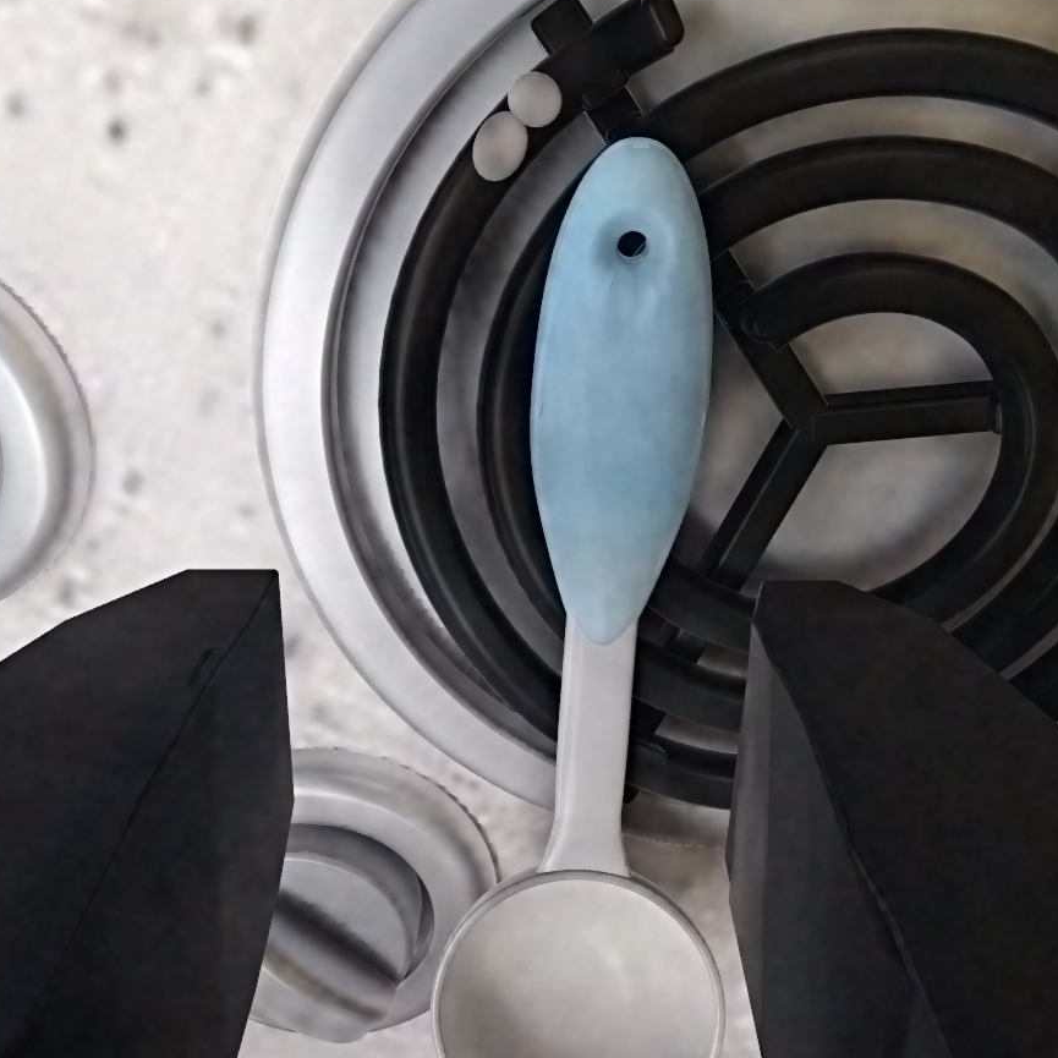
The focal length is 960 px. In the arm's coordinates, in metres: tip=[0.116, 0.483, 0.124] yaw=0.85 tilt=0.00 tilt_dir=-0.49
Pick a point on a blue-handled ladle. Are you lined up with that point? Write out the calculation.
Blue-handled ladle: at (497, 985)
Going straight down, the gripper lands at: (514, 498)
Error right in the image ≈ -0.003 m
Error up in the image ≈ -0.072 m
Image right, in the arm's axes = (cos(yaw), sin(yaw)) = (cos(0.85), sin(0.85)) = (0.660, 0.751)
Image up, in the arm's axes = (-sin(yaw), cos(yaw)) = (-0.751, 0.660)
Move = error right × image right + error up × image up = -0.003 × (0.660, 0.751) + (-0.072) × (-0.751, 0.660) = (0.052, -0.050) m
Target = tip + move = (0.116, 0.483) + (0.052, -0.050) = (0.168, 0.433) m
Length of the move = √(0.052² + (-0.050)²) = 0.072 m
Lined up (within 0.02 m)? 0.072 ≥ 0.02, so no
